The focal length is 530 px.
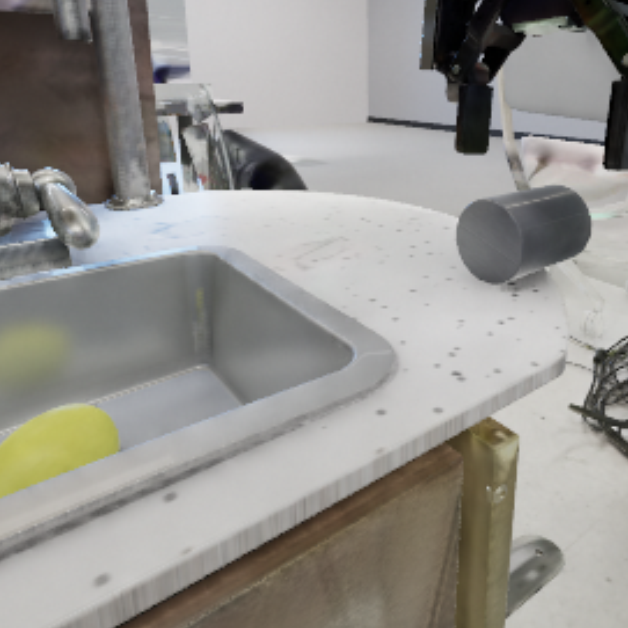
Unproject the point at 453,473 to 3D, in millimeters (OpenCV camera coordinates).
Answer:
(45, 45, 169)

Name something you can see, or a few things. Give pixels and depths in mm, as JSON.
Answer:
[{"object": "grey cylinder", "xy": [527, 239], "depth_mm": 233}, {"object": "tap lever", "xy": [75, 218], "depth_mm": 277}]

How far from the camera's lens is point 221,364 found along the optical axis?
0.319 metres

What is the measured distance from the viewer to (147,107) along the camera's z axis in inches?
17.55

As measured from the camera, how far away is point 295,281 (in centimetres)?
27.4

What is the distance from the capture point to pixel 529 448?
1007 millimetres

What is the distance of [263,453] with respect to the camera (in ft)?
0.520

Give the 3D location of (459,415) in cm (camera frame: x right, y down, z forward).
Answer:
(4.8, 2.8, 16.8)

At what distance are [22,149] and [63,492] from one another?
0.359m

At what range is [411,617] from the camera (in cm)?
18.1

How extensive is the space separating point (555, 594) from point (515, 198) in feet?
2.302

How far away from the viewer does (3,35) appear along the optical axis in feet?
1.257

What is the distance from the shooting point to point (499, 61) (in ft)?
0.831
